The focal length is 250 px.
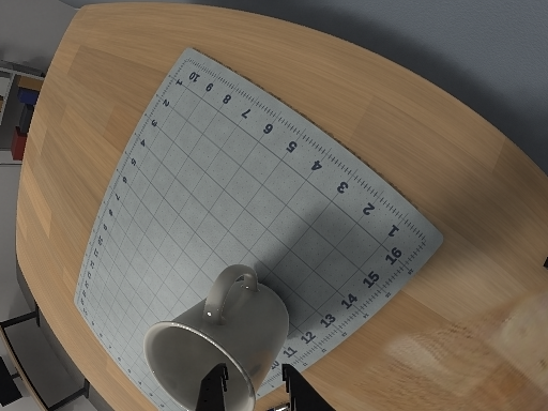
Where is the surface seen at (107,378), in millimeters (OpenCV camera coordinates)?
(-326, 339, 330)

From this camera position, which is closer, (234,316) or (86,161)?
(234,316)

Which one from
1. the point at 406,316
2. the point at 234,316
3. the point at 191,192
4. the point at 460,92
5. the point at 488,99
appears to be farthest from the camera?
the point at 460,92

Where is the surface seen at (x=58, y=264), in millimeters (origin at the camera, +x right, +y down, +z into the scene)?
(-415, 114, 346)

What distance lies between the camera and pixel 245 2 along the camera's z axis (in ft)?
1.576

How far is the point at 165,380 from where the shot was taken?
0.134 meters

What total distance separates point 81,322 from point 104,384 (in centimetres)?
15.7

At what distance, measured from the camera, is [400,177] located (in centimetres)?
17.1

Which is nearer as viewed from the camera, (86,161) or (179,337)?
(179,337)

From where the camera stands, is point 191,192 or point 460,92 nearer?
point 191,192

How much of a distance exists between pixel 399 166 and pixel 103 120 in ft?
1.160

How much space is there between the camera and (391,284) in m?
0.174

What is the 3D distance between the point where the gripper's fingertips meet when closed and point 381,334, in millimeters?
109

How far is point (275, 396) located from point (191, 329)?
7.02 inches

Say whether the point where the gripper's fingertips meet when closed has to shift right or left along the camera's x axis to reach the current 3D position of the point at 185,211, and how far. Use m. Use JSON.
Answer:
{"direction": "left", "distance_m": 0.075}

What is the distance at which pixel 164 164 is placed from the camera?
0.234m

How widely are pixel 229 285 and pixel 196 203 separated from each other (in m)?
0.110

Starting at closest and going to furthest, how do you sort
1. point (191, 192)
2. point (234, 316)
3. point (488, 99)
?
point (234, 316), point (191, 192), point (488, 99)

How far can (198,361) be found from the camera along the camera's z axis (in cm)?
16.7

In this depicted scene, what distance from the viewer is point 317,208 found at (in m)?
0.189

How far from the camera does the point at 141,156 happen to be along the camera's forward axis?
24.4cm

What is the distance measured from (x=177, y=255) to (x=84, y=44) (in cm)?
44.0

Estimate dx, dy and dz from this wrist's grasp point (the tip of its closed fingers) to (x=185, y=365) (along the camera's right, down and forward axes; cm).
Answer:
(-5.8, 1.8, 1.8)

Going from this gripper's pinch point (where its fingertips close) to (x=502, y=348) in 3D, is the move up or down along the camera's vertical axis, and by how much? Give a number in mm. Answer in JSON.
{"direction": "down", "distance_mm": 34}

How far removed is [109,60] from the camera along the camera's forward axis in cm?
27.0

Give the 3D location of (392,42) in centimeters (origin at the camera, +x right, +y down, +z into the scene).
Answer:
(20.8, -28.8, 34.1)

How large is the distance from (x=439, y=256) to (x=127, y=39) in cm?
44.5
